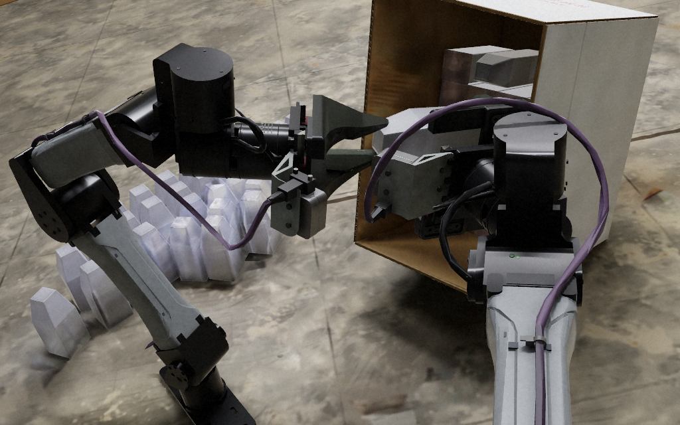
viewer distance to point x=306, y=46	2111 mm
measured distance point x=311, y=8 to point x=617, y=343	1678 mm
point x=266, y=378 observed depth	1076 mm
farther from viewpoint point x=311, y=8 vs point x=617, y=343	Point x=311, y=8
point x=356, y=362 depth estimate	1075 mm
point x=62, y=344 observed depth	1153 mm
sensor-to-point x=579, y=179 distance	1027 mm
